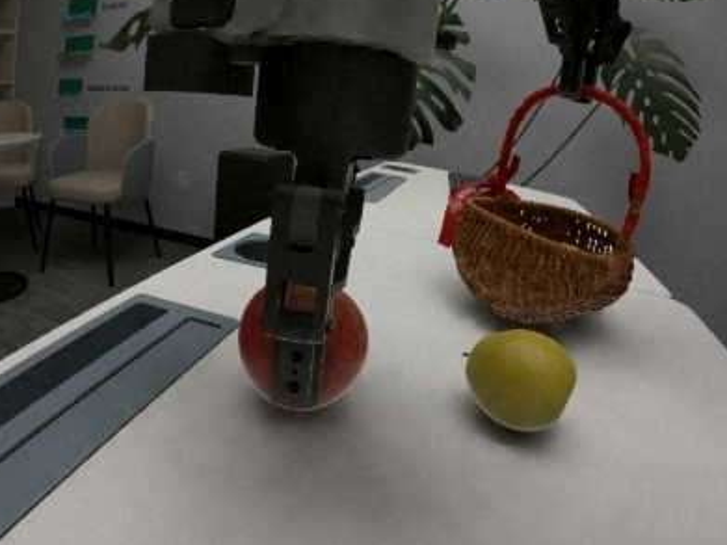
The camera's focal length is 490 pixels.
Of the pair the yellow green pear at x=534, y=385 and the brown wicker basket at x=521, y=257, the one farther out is the brown wicker basket.
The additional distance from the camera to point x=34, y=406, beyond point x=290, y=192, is 43 millimetres.
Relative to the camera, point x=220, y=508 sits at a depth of 188 millimetres.
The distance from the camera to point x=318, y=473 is 221 millimetres.
